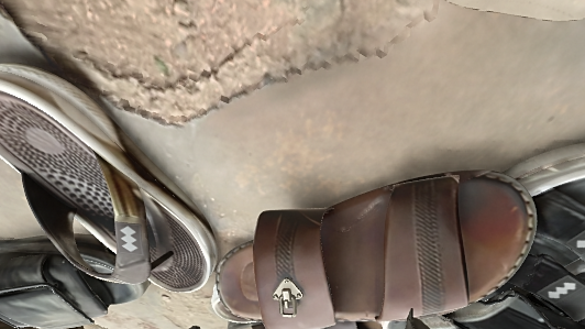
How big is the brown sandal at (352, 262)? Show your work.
Real size ≈ 30.1 cm
Opposite edges: (217, 292), (536, 222)
Apparent size = √((536 − 217)² + (292 − 222)²) = 327 px
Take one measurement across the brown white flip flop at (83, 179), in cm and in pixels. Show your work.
Real size ≈ 10.3 cm
Opposite edges: (39, 224), (128, 136)
Apparent size = √((128 − 39)² + (224 − 136)²) = 125 px
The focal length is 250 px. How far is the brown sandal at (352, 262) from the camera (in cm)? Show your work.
Depth = focal length × real size ÷ apparent size = 250 × 30.1 ÷ 327 = 23.0 cm
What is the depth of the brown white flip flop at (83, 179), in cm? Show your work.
Depth = focal length × real size ÷ apparent size = 250 × 10.3 ÷ 125 = 20.6 cm
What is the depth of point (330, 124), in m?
0.20
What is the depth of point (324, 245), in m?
0.24
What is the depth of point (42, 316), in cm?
28.5
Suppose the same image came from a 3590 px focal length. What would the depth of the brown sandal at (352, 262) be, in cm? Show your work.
Depth = focal length × real size ÷ apparent size = 3590 × 30.1 ÷ 327 = 330.5 cm
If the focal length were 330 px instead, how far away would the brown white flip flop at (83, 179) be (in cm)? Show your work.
Depth = focal length × real size ÷ apparent size = 330 × 10.3 ÷ 125 = 27.2 cm
